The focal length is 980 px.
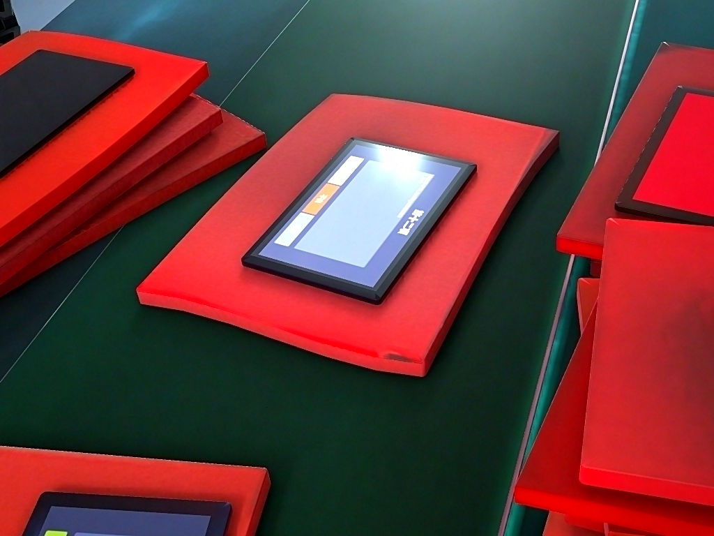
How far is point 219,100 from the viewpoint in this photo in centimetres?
132.6

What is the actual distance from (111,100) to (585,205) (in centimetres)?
58.6

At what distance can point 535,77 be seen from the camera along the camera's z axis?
129.6cm

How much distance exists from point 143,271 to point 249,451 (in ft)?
0.962

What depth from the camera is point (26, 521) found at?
0.799 meters

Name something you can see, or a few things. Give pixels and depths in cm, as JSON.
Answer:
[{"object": "tablet screen", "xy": [353, 240], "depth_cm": 102.0}, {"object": "black tablet", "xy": [355, 291], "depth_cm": 96.1}, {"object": "red tray", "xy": [413, 329], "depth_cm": 92.7}]

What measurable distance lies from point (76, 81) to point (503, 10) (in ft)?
2.071

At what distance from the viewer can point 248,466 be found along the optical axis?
84.8cm

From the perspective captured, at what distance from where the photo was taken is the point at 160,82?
1.216 meters

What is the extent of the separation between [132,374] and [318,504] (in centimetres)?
24.7

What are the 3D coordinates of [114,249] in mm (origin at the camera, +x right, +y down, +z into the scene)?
(-273, -21, 1098)

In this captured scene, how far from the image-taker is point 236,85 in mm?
1353

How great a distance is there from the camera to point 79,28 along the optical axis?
60.50 inches

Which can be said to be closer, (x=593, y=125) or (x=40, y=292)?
(x=40, y=292)

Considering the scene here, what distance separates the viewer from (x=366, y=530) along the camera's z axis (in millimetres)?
788

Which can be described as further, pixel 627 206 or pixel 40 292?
pixel 40 292

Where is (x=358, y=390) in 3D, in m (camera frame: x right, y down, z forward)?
(0.002, 0.113, 0.903)
